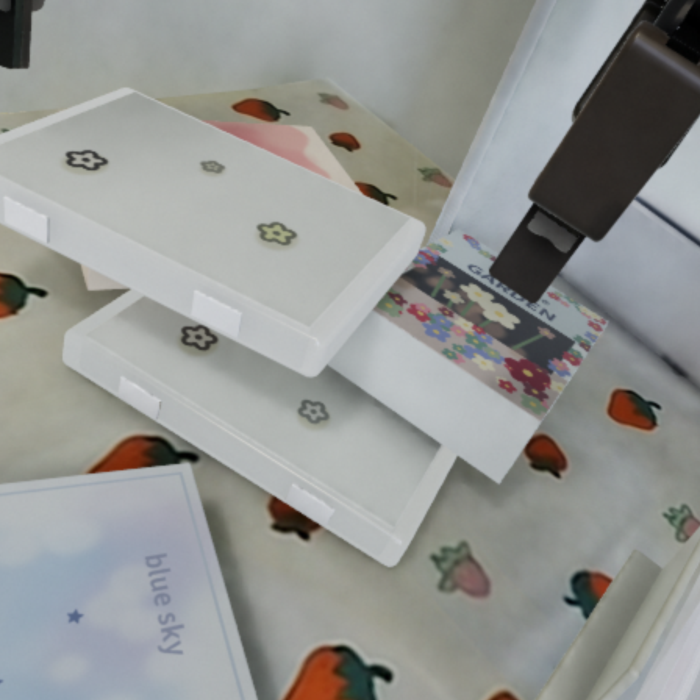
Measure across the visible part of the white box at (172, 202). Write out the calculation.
Actual span ~ 20.2 cm
Endpoints: (19, 126), (374, 304)
Span in the image = sqrt((374 - 19)**2 + (304 - 126)**2) = 397 px
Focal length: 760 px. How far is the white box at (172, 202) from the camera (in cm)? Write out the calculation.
Depth = focal length * actual span / span in the image = 760 * 20.2 / 397 = 38.7 cm
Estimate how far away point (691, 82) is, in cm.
19.6
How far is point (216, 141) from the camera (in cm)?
42.7
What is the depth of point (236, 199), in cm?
38.7
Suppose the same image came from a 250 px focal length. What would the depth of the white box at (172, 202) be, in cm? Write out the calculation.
Depth = focal length * actual span / span in the image = 250 * 20.2 / 397 = 12.7 cm
